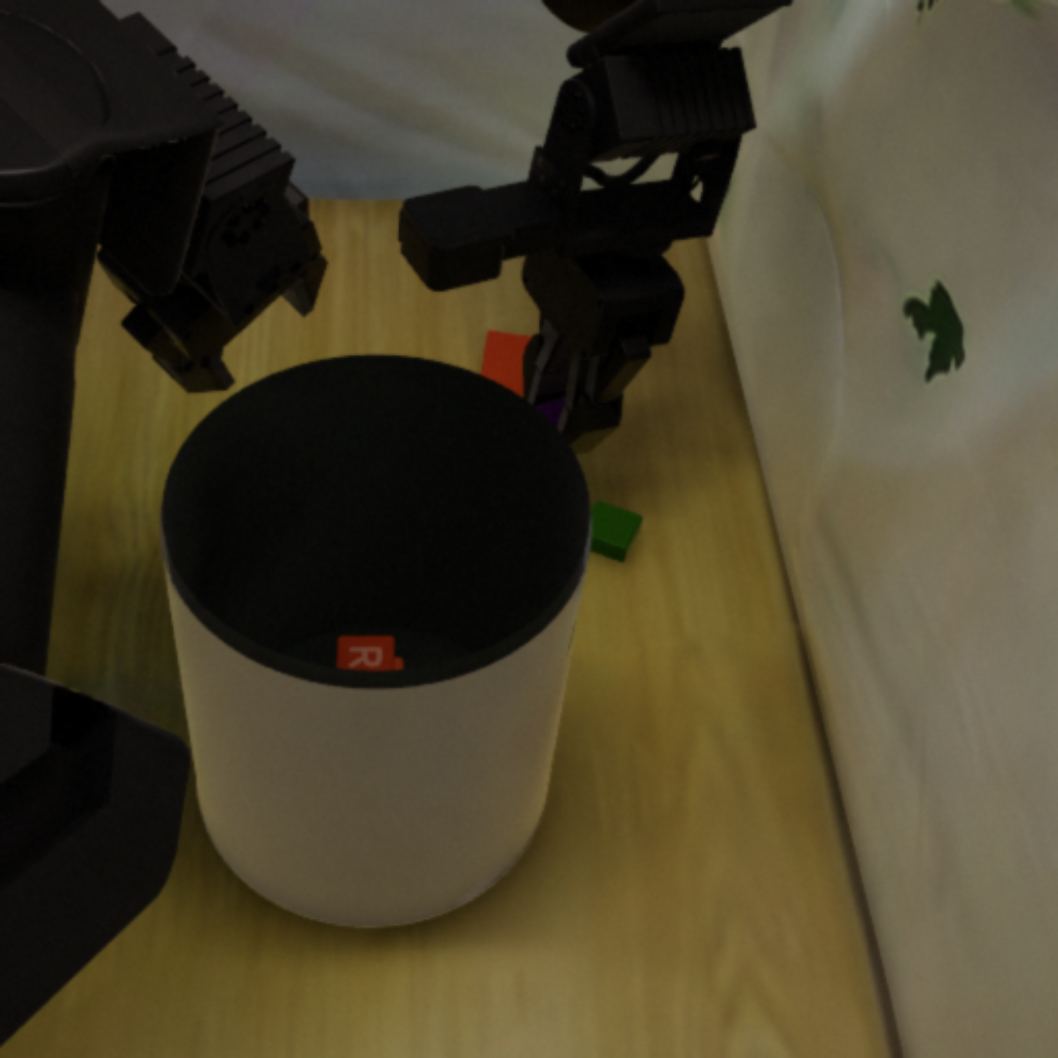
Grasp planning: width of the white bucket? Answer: I'd say 16.9 cm.
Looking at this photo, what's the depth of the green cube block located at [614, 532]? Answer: Looks like 93.1 cm.
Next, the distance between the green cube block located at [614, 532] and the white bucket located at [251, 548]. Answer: It comes to 24.3 cm.
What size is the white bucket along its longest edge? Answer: 27.8 cm or so.
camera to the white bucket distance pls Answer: Depth: 78.4 cm.
